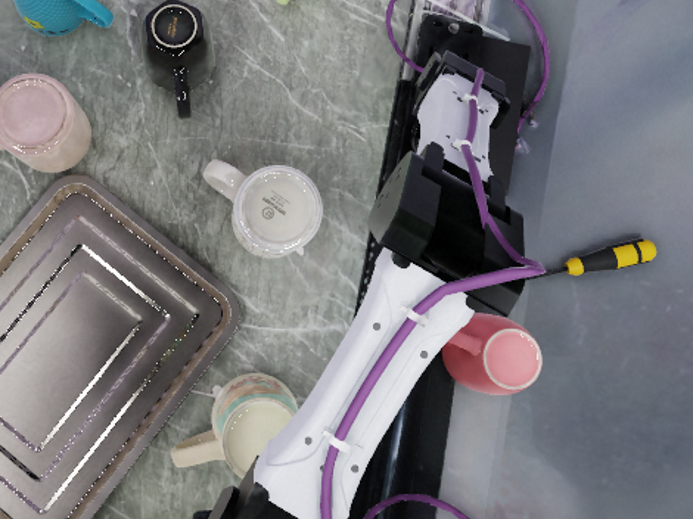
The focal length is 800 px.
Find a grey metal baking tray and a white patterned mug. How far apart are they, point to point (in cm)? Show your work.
Grey metal baking tray: pixel (111, 333), depth ~ 87.5 cm
White patterned mug: pixel (292, 211), depth ~ 79.1 cm
Difference across the image ~ 23.7 cm
Depth difference = 87.5 - 79.1 = 8.4 cm
Distance = sqrt(difference across the image**2 + depth difference**2) = sqrt(23.7**2 + 8.4**2) = 25.1 cm
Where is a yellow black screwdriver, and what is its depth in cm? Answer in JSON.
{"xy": [600, 261], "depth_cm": 88.4}
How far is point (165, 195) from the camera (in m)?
0.91
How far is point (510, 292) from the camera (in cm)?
49.3
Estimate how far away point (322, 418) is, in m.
0.51
